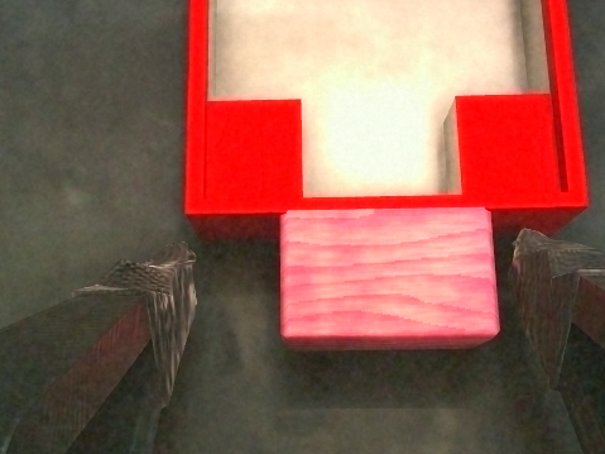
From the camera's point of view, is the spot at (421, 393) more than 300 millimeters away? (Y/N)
N
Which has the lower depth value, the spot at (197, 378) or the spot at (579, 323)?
the spot at (579, 323)
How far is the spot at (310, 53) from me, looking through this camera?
approx. 172 millimeters
